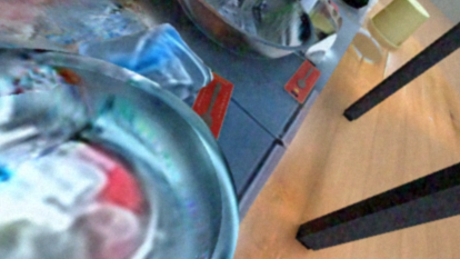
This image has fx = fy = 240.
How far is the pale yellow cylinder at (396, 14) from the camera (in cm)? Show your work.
Physical size ≈ 24.6 cm
Edge pixels: (387, 5), (413, 32)
Size in the image = √((413 - 387)² + (32 - 5)²) = 37 px
Distance from the camera = focal length × physical size / size in the image = 240 × 24.6 / 37 = 159.6 cm
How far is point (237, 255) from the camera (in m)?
0.44
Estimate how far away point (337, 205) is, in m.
0.62
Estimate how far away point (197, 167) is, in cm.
22.2
